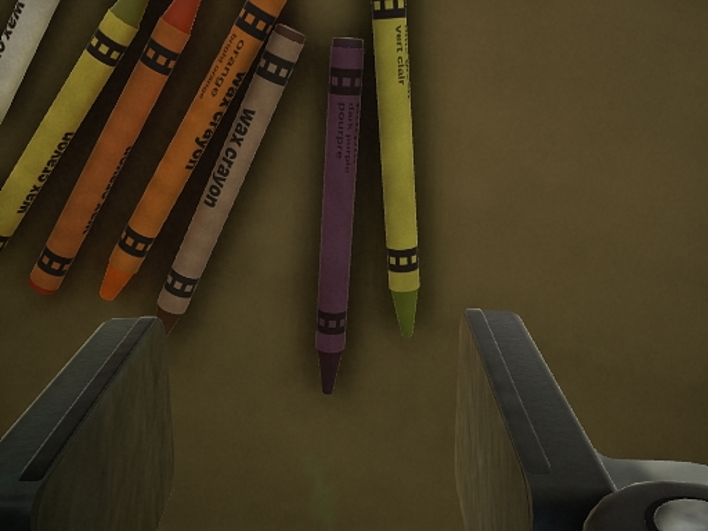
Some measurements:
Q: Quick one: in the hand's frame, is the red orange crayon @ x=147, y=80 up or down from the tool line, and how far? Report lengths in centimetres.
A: up by 3.1 cm
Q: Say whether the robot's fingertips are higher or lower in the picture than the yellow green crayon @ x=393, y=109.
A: lower
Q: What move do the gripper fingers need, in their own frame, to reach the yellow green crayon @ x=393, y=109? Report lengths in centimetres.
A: right by 1.4 cm, up by 2.4 cm and forward by 10.2 cm
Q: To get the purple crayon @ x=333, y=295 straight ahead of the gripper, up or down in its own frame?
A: down
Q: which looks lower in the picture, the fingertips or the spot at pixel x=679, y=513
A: the spot at pixel x=679, y=513
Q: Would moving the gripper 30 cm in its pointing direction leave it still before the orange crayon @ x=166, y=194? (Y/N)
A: N
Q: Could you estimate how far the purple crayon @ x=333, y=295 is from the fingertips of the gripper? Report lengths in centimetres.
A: about 10.8 cm
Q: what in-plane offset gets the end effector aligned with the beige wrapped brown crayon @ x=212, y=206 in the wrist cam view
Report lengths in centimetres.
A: left by 3.1 cm and up by 0.0 cm
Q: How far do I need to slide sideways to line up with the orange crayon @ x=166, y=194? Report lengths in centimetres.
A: left by 4.2 cm
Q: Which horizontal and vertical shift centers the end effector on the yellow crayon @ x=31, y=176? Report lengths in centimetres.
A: left by 7.6 cm and up by 0.7 cm
